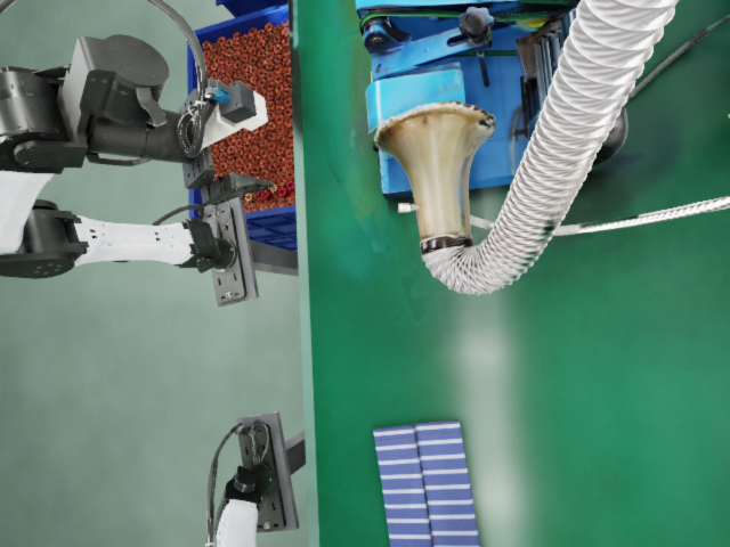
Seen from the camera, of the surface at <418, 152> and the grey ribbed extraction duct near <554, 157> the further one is the surface at <418, 152>.
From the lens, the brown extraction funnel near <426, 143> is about 63.3 cm away.
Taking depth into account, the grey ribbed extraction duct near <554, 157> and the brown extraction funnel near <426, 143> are 20.7 cm apart.
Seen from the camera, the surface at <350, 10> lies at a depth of 91.2 cm.
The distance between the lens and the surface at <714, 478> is 67.2 cm.
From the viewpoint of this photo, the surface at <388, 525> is 81.1 cm away.
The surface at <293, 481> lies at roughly 169.8 cm from the camera.
